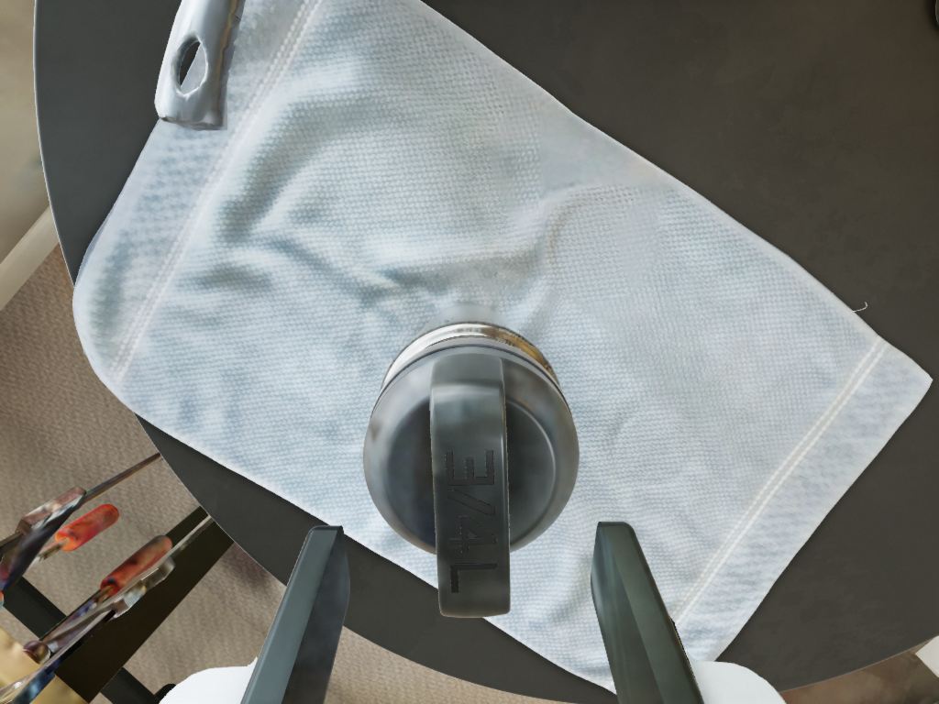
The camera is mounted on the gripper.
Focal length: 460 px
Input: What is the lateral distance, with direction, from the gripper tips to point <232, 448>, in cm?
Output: left 21 centimetres
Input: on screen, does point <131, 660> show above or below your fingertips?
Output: below
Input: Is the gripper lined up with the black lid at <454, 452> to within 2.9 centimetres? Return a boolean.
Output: true
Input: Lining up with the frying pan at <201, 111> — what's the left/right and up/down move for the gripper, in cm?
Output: left 17 centimetres, up 10 centimetres
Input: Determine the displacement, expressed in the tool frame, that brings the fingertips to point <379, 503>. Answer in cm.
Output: left 3 centimetres, down 3 centimetres, forward 4 centimetres
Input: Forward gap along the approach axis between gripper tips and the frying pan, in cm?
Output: roughly 24 centimetres
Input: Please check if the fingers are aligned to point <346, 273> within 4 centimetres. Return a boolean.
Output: false
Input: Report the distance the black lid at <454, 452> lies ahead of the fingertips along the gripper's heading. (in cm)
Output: roughly 2 centimetres
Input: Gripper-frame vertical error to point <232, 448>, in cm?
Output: down 16 centimetres
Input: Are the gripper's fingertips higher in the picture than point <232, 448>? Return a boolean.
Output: false
